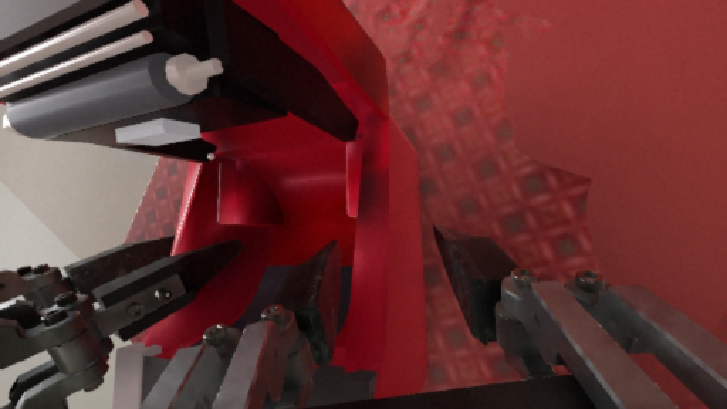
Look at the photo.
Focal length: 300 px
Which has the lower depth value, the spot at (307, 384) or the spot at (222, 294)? the spot at (307, 384)
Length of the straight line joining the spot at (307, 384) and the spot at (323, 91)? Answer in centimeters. 8.8 centimetres
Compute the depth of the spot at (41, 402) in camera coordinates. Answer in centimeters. 8.7 centimetres
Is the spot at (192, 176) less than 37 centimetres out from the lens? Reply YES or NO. YES
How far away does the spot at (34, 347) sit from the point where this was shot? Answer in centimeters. 8.5 centimetres
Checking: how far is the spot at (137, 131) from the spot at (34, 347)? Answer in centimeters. 6.8 centimetres
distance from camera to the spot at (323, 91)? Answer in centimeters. 10.2 centimetres
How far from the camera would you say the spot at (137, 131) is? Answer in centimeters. 8.6 centimetres
